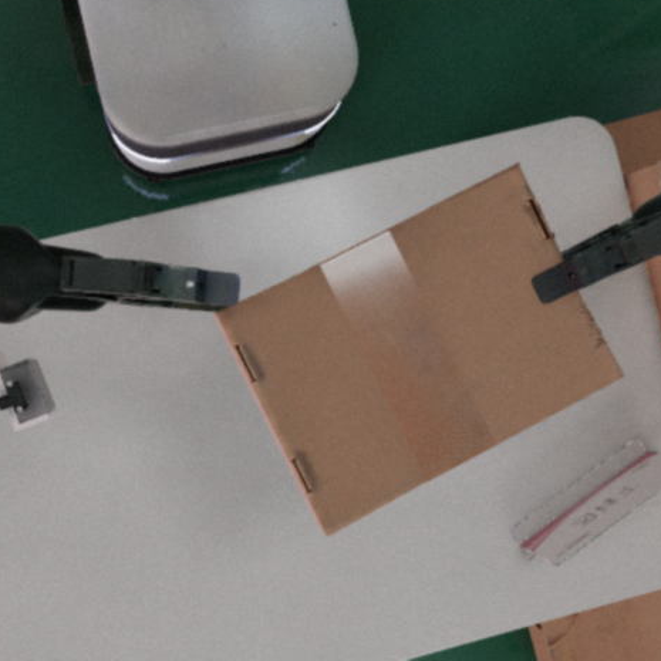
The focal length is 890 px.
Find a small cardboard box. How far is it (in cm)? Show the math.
Pixel: (474, 331)
Edges: (268, 426), (536, 292)
Size in pixels = √((536 − 268)² + (426 − 292)²) = 300 px
Physical size ≈ 21.6 cm
Distance = focal length × physical size ÷ size in pixels = 890 × 21.6 ÷ 300 = 64.1 cm
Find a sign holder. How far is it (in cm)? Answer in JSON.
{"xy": [579, 523], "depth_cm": 103.4}
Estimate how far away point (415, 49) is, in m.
1.751
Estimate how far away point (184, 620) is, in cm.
105.6
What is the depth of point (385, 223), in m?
1.088
